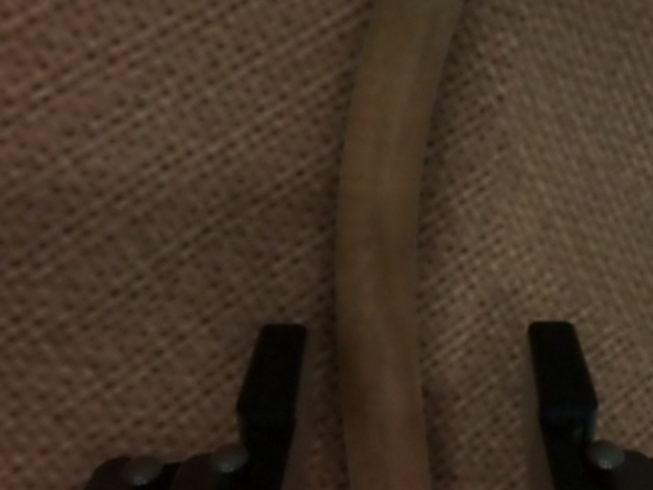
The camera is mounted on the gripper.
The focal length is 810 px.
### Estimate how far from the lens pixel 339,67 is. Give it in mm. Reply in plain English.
The range from the camera to pixel 339,67 is 130 mm.

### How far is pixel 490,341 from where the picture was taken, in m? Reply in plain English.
The range from the camera to pixel 490,341 is 0.144 m.

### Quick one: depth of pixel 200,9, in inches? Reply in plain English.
Pixel 200,9 is at a depth of 4.8 in.

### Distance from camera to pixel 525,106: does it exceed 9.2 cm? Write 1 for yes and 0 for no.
1

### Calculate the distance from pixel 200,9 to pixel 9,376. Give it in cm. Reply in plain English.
The 3D distance between pixel 200,9 and pixel 9,376 comes to 6.1 cm.

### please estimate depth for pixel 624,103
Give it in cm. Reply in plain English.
Pixel 624,103 sits 14.1 cm from the camera.

